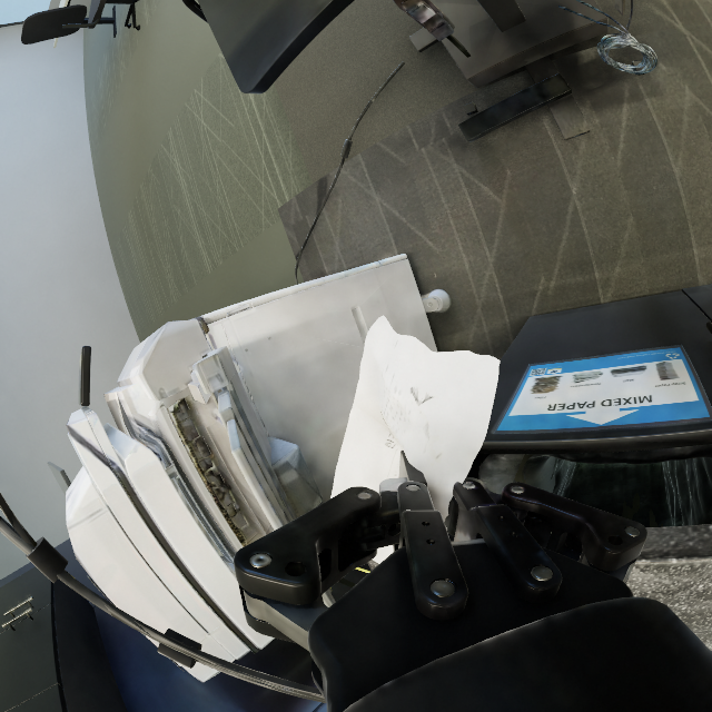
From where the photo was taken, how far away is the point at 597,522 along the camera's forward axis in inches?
3.34

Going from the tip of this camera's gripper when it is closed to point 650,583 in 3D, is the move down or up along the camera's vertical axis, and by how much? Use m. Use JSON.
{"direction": "down", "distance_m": 0.106}

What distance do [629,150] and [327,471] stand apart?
3.642 ft

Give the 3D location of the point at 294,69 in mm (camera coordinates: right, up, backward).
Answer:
(-252, 1170, -1062)

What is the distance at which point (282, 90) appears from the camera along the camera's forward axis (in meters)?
1.141

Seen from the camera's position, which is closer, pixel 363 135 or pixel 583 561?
pixel 583 561

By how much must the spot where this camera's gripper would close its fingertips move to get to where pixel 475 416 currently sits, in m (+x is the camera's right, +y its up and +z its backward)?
(0.015, 0.033, 0.036)

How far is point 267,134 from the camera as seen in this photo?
4.242 feet

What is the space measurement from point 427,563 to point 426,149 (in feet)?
3.694

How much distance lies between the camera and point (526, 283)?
3.022 feet

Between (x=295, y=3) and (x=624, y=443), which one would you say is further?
(x=624, y=443)

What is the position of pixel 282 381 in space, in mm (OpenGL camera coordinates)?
(-150, -51, -693)

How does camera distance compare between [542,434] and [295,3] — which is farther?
[542,434]

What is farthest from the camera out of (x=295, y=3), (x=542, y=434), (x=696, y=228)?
(x=696, y=228)

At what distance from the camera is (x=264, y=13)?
20.9 centimetres

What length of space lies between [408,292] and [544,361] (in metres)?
0.561

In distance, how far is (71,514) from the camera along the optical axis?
1.211 ft

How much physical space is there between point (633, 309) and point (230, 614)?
1.089 m

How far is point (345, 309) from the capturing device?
84.7cm

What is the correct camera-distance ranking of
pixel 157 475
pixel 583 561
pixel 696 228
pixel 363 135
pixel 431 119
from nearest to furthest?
pixel 583 561
pixel 157 475
pixel 696 228
pixel 431 119
pixel 363 135

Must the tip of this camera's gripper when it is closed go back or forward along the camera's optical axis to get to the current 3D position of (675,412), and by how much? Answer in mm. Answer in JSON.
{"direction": "forward", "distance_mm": 105}

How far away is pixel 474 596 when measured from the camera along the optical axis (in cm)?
6.6

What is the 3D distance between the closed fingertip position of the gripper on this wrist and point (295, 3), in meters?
0.378

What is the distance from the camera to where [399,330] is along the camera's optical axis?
100.3 cm

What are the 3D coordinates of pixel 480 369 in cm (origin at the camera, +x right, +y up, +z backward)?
(5.1, -0.6, -13.7)

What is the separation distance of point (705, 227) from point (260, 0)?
1041 mm

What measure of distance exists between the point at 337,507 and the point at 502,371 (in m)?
0.578
